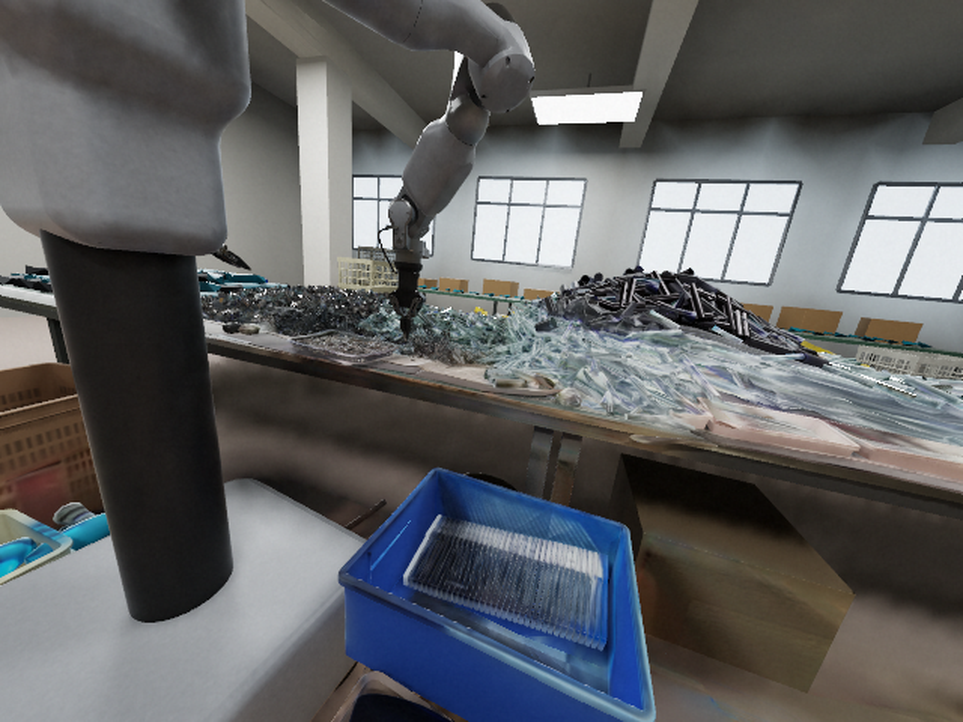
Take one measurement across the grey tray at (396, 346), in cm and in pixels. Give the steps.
Physical size ≈ 26.2 cm
Edge pixels: (301, 336), (391, 356)
Size in pixels = √((391 - 301)² + (356 - 336)²) = 92 px
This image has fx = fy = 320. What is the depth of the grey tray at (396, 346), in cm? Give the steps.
Depth = focal length · physical size / size in pixels = 320 · 26.2 / 92 = 91.1 cm
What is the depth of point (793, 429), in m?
0.617
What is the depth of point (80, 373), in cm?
38.2
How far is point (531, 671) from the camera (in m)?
0.354
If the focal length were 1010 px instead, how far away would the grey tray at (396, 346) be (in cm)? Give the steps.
Depth = focal length · physical size / size in pixels = 1010 · 26.2 / 92 = 287.6 cm
